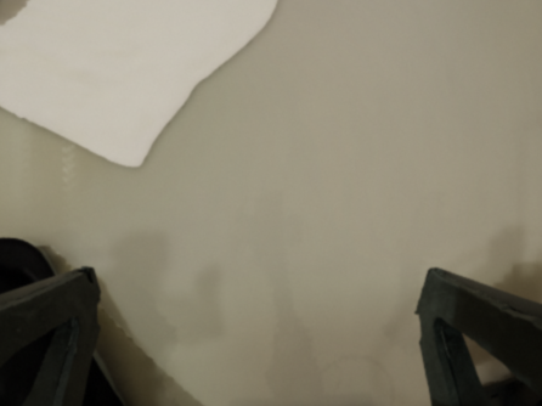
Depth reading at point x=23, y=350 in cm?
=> The distance between the lens and point x=23, y=350 is 23.4 centimetres.
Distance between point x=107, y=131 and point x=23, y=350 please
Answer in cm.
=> Taking depth into account, point x=107, y=131 and point x=23, y=350 are 27.0 centimetres apart.
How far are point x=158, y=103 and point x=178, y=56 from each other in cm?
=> The Euclidean distance from point x=158, y=103 to point x=178, y=56 measures 6.4 centimetres.
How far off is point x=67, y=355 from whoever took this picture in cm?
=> Relative to the camera, point x=67, y=355 sits at a depth of 6.3 centimetres.
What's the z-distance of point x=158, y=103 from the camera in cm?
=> From the viewpoint of this photo, point x=158, y=103 is 35.8 centimetres away.
